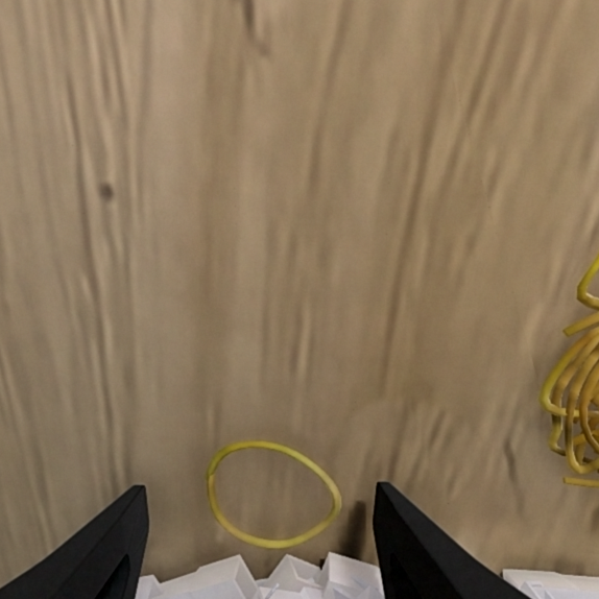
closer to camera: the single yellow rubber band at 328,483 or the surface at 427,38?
the surface at 427,38

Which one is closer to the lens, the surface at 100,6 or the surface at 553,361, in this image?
the surface at 100,6

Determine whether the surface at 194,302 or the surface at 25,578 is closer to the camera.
the surface at 25,578

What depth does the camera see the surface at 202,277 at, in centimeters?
9 cm

